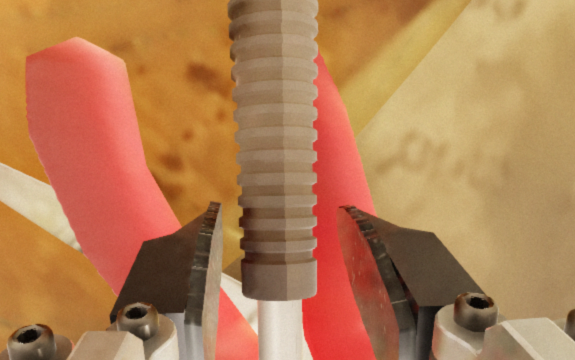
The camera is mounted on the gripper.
Point 539,18 is how far from the camera?
=> 167 millimetres.
Which is at less depth: point 436,332 or the yellow handled scissors located at 13,185?
=> Point 436,332.
Report the point-to-point distance between the red handled pliers located at 121,208 and the yellow handled scissors located at 13,185.
=> 44 millimetres.
Please give distance of point 436,332 from point 330,123.
=> 90 millimetres.
Relative to the camera, is point 234,335 nearer than point 477,22? Write 1 for yes and 0 for no.
=> 1
Say the depth of the red handled pliers located at 121,208.
=> 128 millimetres.
What's the z-distance of point 330,123 from the camera?
=> 152 millimetres.
Along the viewing direction, how far away is point 463,174?
=> 166 millimetres.
